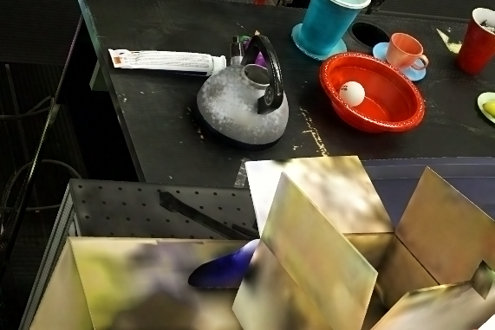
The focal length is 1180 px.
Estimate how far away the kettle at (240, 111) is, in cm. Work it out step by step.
Actual size ≈ 15.0 cm
Edges: (221, 143), (276, 55)
Apparent size = sqrt((276 - 221)^2 + (143 - 55)^2) = 104 px
Depth = focal length * actual size / apparent size = 1180 * 15.0 / 104 = 170.2 cm
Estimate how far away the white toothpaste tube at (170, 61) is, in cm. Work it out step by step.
Actual size ≈ 15.6 cm
Edges: (111, 57), (213, 65)
Apparent size = sqrt((213 - 111)^2 + (65 - 57)^2) = 102 px
Depth = focal length * actual size / apparent size = 1180 * 15.6 / 102 = 180.5 cm
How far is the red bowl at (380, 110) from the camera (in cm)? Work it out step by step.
Actual size ≈ 17.5 cm
Edges: (320, 66), (419, 123)
Apparent size = sqrt((419 - 320)^2 + (123 - 66)^2) = 114 px
Depth = focal length * actual size / apparent size = 1180 * 17.5 / 114 = 181.1 cm
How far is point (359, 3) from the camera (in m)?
1.928
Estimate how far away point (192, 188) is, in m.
1.486
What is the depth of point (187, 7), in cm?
193.7
